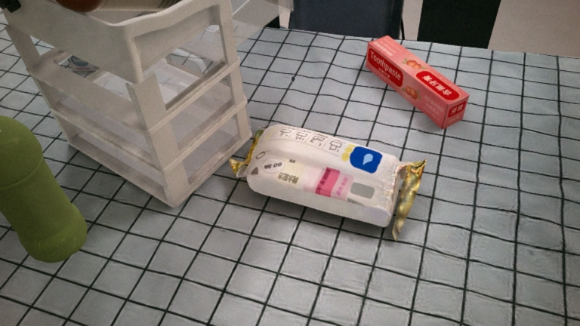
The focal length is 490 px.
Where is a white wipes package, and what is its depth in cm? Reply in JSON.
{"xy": [313, 164], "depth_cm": 57.3}
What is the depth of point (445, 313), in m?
0.488
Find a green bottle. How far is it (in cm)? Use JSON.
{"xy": [44, 219], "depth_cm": 50.5}
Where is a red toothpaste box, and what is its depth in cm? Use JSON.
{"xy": [432, 84], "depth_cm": 67.2}
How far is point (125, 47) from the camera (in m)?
0.445
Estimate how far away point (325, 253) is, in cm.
54.5
